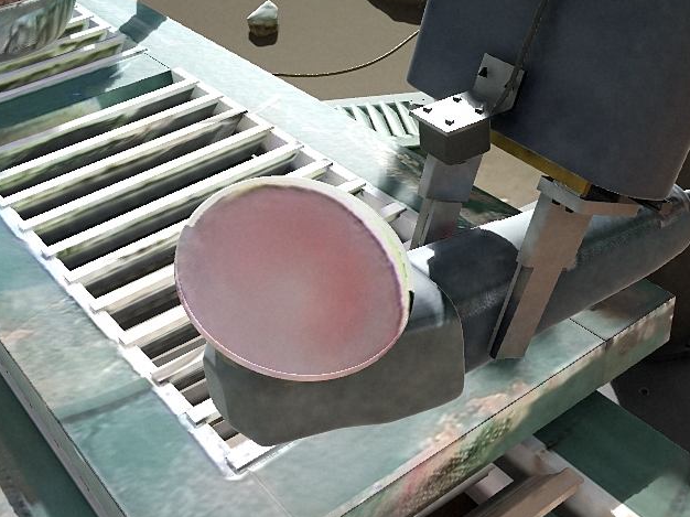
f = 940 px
How far back from the lens is the angle grinder near [359, 326] (centimetres)?
Answer:
~36.2 cm.
Say the depth of the spot at pixel [451, 471]. (in centimetres)
Answer:
~49.3 cm.
How far from the camera would you say the spot at pixel [662, 440] is (centimetres)?
Answer:
~53.2 cm.
camera to the spot at pixel [633, 167] longer than camera to the spot at pixel [165, 325]?
Answer:
No.
what's the real distance the spot at pixel [165, 325] to the spot at pixel [662, 440]
(in centimetres)
Answer:
~29.8 cm.
When you look at this picture and think about how far things are from the camera, which would you say is nearer, the spot at pixel [585, 273] or the spot at pixel [391, 234]?
Answer:
The spot at pixel [391, 234].
Where along the depth axis is the spot at pixel [559, 364], counting from the camera (centimetres)?
Answer:
~52.3 cm.
